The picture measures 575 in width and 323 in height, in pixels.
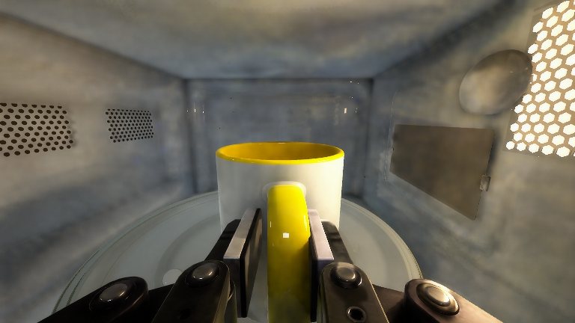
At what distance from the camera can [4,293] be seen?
0.387ft

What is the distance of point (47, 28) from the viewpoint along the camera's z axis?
0.13 meters

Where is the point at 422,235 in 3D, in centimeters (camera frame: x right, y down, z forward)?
(11.0, 6.1, 15.8)

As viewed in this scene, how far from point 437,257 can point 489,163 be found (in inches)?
3.07

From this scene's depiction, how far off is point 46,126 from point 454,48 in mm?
298

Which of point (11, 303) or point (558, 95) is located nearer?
point (558, 95)

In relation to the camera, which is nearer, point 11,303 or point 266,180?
point 266,180

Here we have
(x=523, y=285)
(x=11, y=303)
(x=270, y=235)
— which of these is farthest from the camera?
(x=11, y=303)

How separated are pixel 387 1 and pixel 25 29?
21.6 centimetres

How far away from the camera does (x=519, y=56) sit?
3.48 inches

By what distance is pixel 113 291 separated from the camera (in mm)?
42

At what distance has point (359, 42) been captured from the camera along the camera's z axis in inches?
5.85

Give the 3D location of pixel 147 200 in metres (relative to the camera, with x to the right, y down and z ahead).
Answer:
(-0.171, 0.048, 0.237)

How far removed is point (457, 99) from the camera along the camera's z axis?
0.404 ft

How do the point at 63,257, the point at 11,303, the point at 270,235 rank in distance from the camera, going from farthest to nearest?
the point at 63,257
the point at 11,303
the point at 270,235

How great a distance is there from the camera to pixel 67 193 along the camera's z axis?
0.16m

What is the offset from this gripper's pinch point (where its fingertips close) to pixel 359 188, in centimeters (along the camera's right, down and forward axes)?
(11.9, 1.2, 21.7)

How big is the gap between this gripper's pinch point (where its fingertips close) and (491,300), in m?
0.12

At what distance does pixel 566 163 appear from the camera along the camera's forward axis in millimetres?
74

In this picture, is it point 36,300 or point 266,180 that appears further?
point 36,300

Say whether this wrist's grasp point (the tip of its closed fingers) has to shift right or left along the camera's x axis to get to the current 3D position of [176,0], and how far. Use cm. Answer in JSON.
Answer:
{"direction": "left", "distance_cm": 5.2}

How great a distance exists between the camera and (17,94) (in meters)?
0.13

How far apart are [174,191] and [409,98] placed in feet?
1.02

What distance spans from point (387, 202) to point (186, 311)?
22.8cm

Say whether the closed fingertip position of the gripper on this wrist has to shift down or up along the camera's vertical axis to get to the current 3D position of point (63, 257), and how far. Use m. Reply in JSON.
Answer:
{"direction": "down", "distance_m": 0.041}

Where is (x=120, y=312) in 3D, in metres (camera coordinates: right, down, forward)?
(-0.034, 0.030, 0.039)

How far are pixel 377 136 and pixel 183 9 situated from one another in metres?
0.23
